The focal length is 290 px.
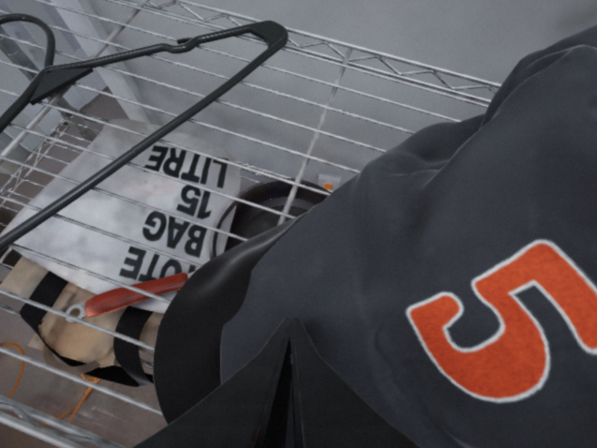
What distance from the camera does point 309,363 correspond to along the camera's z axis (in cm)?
6.6

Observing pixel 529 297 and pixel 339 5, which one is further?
pixel 339 5

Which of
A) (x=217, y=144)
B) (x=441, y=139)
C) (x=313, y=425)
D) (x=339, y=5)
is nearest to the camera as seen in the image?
(x=313, y=425)

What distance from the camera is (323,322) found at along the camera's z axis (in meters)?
0.109

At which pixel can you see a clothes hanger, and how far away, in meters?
(269, 31), 0.307 meters

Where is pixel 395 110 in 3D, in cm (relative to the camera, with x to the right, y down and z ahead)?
(23.8, -27.8, 71.7)

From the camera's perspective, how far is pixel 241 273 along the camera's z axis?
0.525ft

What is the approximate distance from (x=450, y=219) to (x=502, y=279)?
0.023m

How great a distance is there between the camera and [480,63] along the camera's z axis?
1.902 ft

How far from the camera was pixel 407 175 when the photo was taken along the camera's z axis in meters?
0.114

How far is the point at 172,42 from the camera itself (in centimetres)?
64.5

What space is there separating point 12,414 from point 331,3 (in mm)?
1535

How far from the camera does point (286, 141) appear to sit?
34.93 inches

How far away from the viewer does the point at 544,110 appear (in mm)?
74

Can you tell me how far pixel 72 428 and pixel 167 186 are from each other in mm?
415

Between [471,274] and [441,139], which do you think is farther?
[441,139]

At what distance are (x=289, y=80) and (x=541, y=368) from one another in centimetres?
72.0

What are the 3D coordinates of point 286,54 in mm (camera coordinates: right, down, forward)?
(-26, -363, 629)
